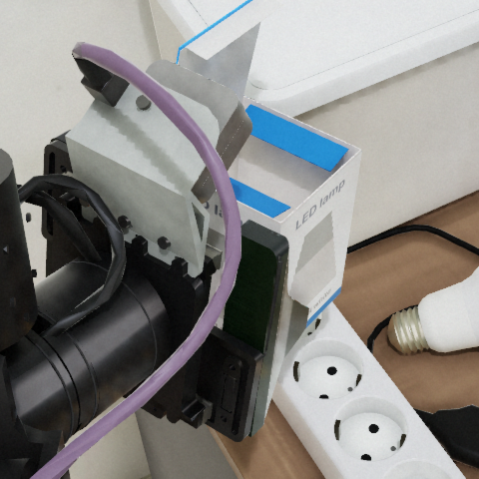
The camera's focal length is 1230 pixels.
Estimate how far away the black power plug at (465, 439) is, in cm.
70.0
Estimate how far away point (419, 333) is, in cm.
70.6
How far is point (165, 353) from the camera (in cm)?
50.2
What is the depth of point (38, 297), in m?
0.472
